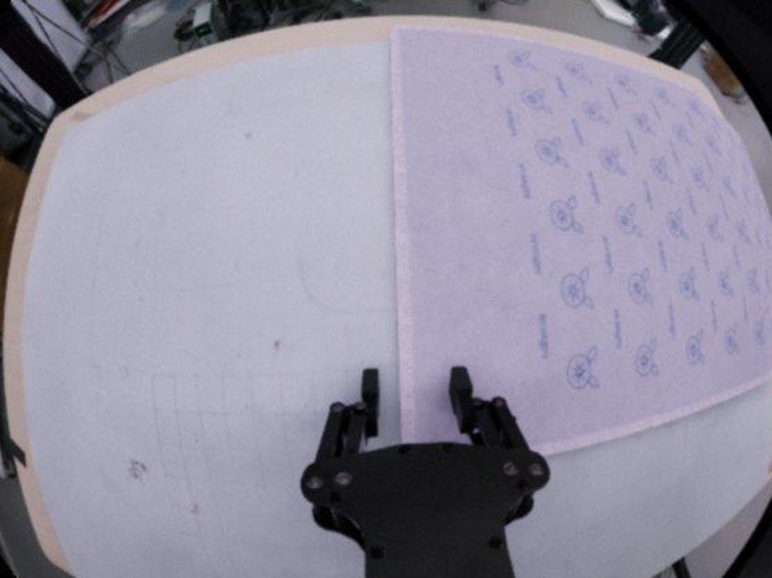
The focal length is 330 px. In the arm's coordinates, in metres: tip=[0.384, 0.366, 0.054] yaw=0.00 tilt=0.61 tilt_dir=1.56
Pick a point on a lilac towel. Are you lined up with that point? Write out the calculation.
Lilac towel: pixel (559, 287)
Going straight down, the gripper lands at: (413, 382)
Error right in the picture ≈ 0.095 m
Error up in the picture ≈ 0.053 m
Picture right, in the arm's axes = (cos(yaw), sin(yaw)) = (cos(0.00), sin(0.00)) = (1.000, 0.000)
Picture up, in the arm's axes = (-sin(yaw), cos(yaw)) = (0.000, 1.000)
Move = error right × picture right + error up × picture up = 0.095 × (1.000, 0.000) + 0.053 × (0.000, 1.000) = (0.095, 0.053) m
Target = tip + move = (0.384, 0.366) + (0.095, 0.053) = (0.479, 0.419) m
Distance to move = √(0.095² + 0.053²) = 0.109 m
Lined up (within 0.02 m)? 0.109 ≥ 0.02, so no
